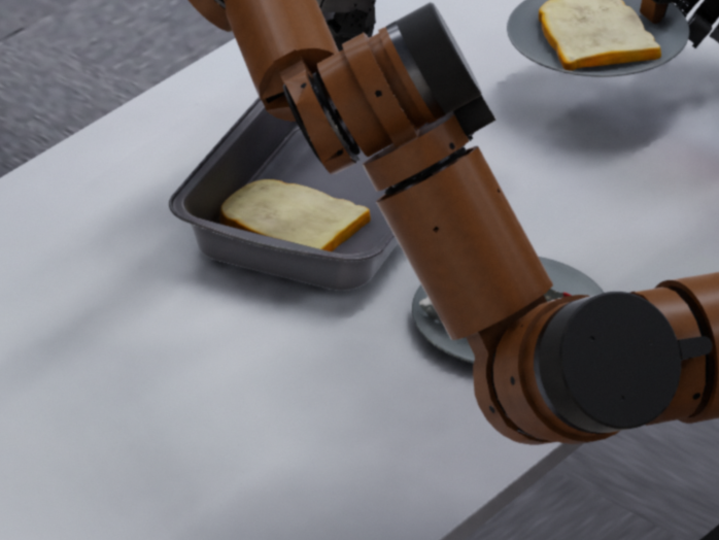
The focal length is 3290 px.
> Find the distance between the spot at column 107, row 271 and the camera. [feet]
11.3
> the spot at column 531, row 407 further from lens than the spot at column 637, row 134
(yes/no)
no
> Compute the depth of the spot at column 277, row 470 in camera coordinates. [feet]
10.4
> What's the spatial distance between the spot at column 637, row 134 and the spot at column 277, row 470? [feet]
2.4
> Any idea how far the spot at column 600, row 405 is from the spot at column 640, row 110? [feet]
3.0
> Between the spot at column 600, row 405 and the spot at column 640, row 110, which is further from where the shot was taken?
spot at column 640, row 110
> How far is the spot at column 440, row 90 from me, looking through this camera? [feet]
9.7
